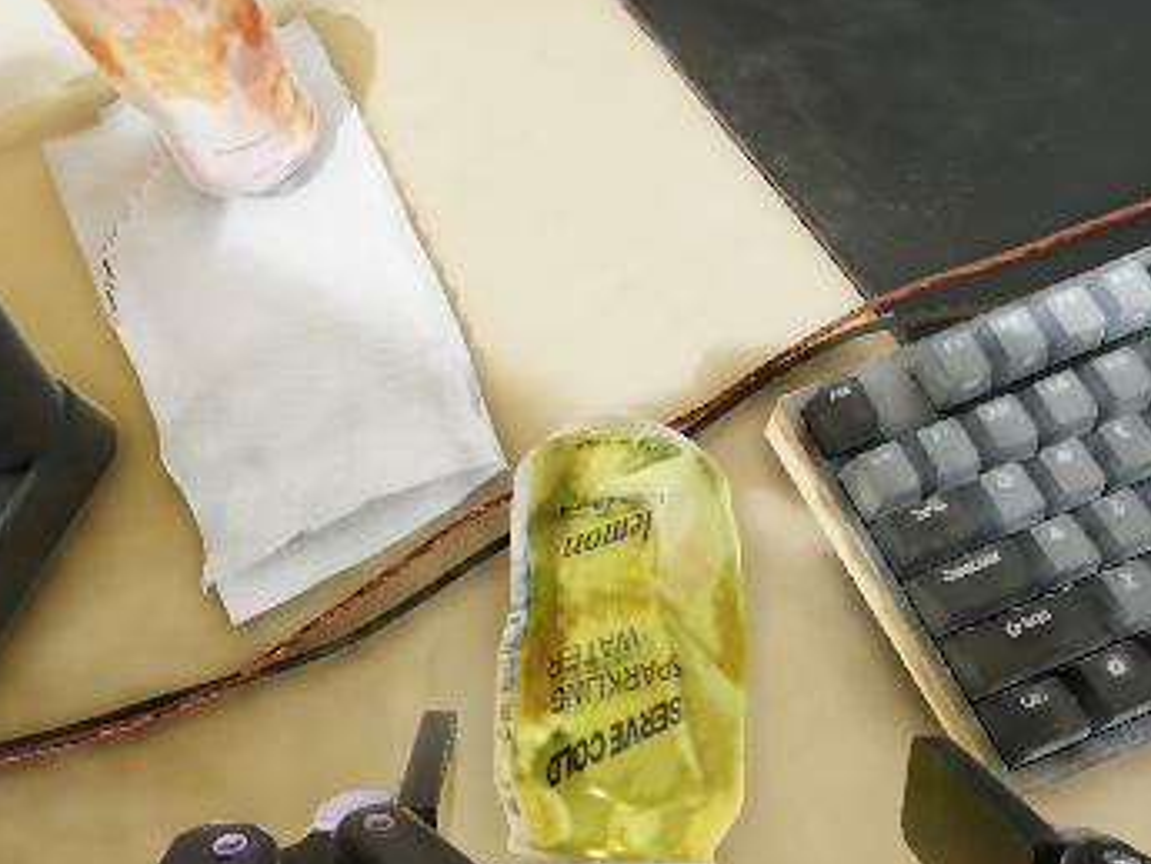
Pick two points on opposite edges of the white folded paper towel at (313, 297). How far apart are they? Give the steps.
True span ≈ 12.7 cm
Opposite edges: (140, 374), (423, 250)
Span in the image = √((423 - 140)² + (374 - 250)²) = 309 px
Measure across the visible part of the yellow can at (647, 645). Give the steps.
True span ≈ 6.8 cm
Opposite edges: (500, 645), (743, 645)
Span in the image = 743 - 500 = 243 px
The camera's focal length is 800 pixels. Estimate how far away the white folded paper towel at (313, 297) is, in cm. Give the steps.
Distance from the camera = focal length · true span / span in the image = 800 · 12.7 / 309 = 32.9 cm
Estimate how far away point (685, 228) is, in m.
0.331
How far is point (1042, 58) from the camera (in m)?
0.336
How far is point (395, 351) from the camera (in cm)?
31.2
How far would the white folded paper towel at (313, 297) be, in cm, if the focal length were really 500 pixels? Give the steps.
Distance from the camera = focal length · true span / span in the image = 500 · 12.7 / 309 = 20.6 cm
